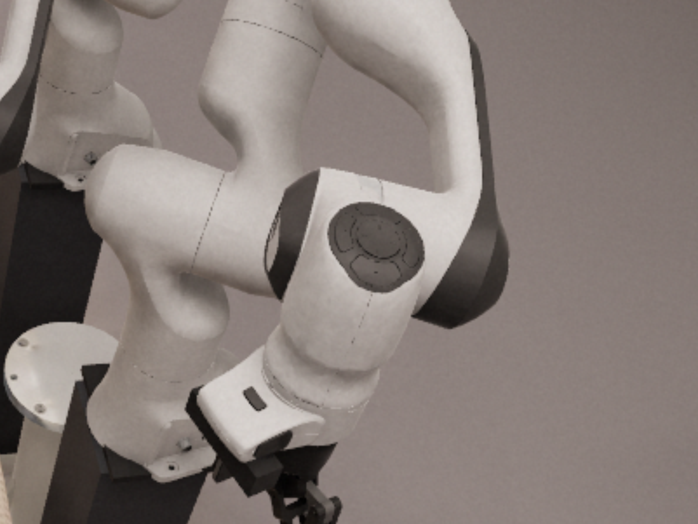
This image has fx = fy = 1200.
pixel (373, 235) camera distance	2.7 feet.
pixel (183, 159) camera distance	4.0 feet.
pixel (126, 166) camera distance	3.9 feet.
